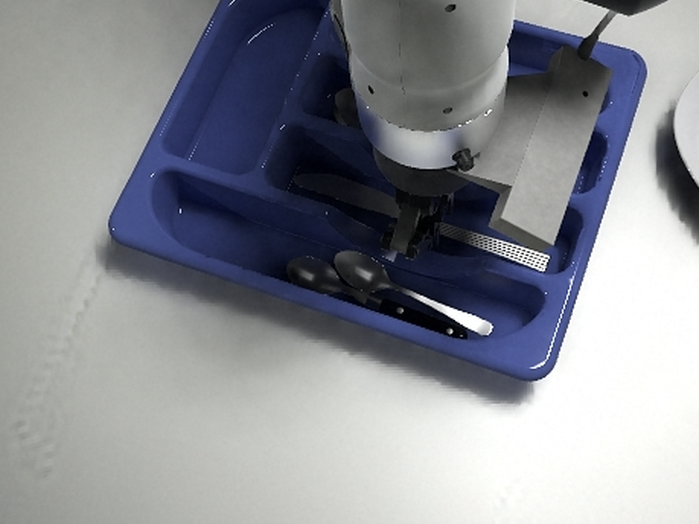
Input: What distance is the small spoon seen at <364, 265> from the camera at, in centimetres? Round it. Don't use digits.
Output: seventy-four centimetres
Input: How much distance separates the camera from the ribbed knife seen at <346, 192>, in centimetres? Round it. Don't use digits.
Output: seventy-six centimetres
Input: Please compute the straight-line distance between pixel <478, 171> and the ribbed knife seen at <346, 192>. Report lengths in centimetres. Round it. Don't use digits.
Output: twenty-one centimetres
